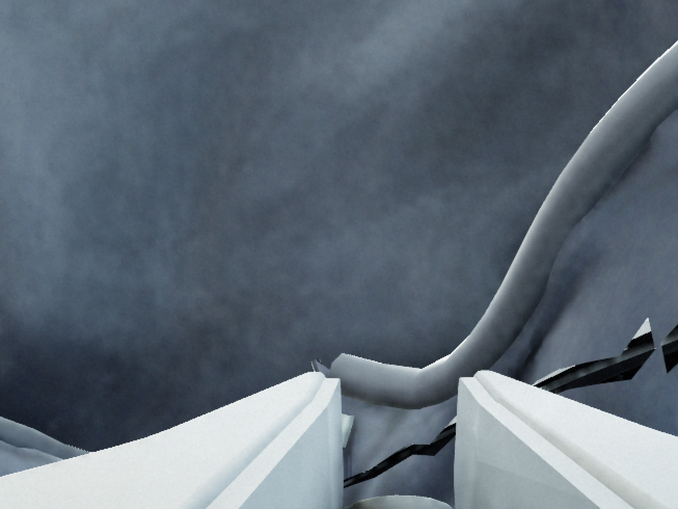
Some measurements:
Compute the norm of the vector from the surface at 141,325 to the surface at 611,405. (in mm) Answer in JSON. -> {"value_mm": 61}
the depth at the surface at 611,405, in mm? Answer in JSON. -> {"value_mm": 96}
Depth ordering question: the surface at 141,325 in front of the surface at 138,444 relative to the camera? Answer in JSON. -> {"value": false}
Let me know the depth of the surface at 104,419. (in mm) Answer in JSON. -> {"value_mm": 139}
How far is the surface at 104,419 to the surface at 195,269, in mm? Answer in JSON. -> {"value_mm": 20}
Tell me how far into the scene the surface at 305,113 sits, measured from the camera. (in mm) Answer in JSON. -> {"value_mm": 147}
